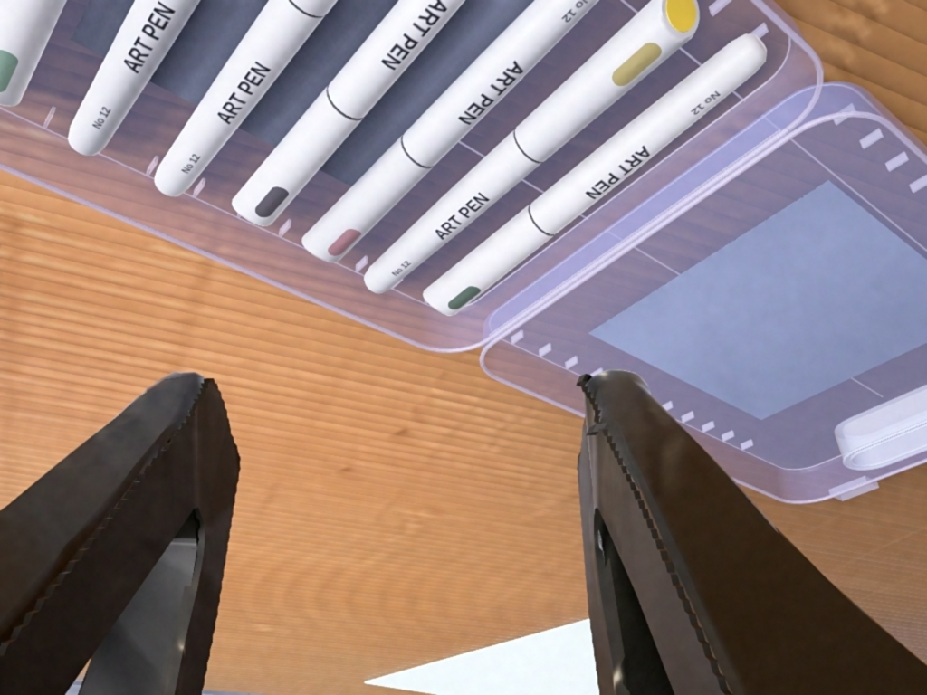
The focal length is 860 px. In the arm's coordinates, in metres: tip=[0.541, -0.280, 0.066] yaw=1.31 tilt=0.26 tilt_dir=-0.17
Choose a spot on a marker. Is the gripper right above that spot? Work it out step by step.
Marker: pixel (511, 158)
Where the gripper would land: above the picture
Offset right in the picture: about 0.022 m
Offset up in the picture: about -0.086 m
Picture right, in the arm's axes = (cos(yaw), sin(yaw)) = (cos(1.31), sin(1.31)) = (0.258, 0.966)
Picture up, in the arm's axes = (-sin(yaw), cos(yaw)) = (-0.966, 0.258)
Move = offset right * picture right + offset up * picture up = 0.022 * (0.258, 0.966) + (-0.086) * (-0.966, 0.258) = (0.089, -0.001) m
New position = tip + move = (0.541, -0.280) + (0.089, -0.001) = (0.630, -0.281) m
Length of the move = sqrt(0.089^2 + (-0.001)^2) = 0.089 m
Lined up (within 0.02 m)? 0.089 >= 0.02, so no
